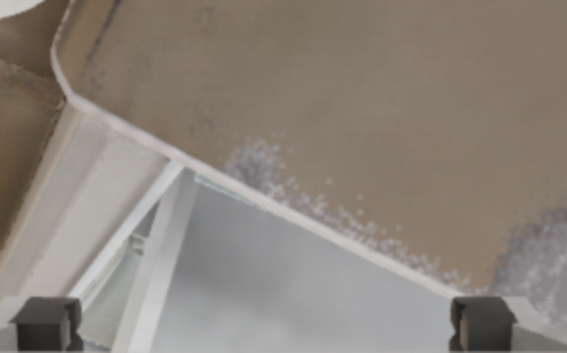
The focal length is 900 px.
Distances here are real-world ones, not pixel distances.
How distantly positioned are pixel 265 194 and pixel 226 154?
2.3 centimetres

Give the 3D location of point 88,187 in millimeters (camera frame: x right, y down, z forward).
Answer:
(-107, 6, 493)

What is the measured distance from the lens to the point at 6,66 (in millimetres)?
1008

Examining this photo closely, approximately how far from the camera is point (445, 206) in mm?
278

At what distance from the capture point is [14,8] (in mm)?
214

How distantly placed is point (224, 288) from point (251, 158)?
368 millimetres

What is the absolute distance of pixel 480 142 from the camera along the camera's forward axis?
247mm

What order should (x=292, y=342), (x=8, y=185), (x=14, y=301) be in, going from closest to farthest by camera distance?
(x=14, y=301)
(x=292, y=342)
(x=8, y=185)

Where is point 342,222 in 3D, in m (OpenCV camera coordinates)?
(0.020, 0.015, 0.303)

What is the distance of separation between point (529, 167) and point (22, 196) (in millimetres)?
786

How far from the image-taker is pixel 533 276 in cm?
29.9

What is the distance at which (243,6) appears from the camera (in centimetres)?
23.0

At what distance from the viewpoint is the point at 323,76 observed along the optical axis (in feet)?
0.799

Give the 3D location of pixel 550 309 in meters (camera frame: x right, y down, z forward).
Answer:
(0.093, 0.046, 0.315)

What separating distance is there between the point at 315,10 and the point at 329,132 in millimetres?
49

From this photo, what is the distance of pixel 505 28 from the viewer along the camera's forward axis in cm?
21.0

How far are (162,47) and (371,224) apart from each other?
9.4cm

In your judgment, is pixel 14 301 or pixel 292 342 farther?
pixel 292 342

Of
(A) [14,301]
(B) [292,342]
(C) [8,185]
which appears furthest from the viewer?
(C) [8,185]

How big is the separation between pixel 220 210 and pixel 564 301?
0.386 metres

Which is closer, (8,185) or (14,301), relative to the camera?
(14,301)

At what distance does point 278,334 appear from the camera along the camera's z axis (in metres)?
0.648
